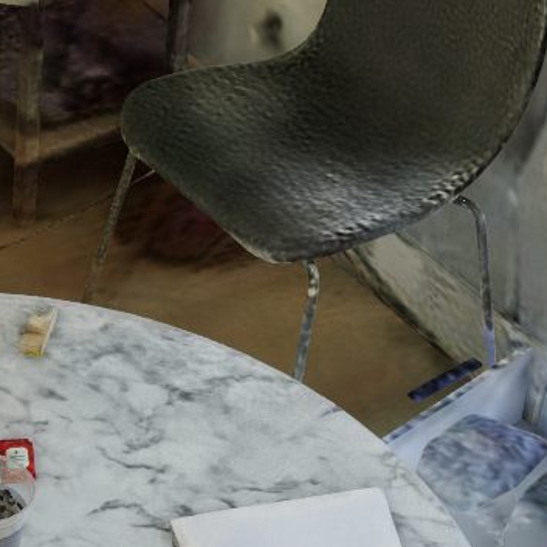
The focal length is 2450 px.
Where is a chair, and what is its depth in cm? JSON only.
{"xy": [400, 120], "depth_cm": 356.9}
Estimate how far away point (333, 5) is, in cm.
366.1
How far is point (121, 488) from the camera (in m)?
2.504
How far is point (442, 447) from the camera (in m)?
3.545
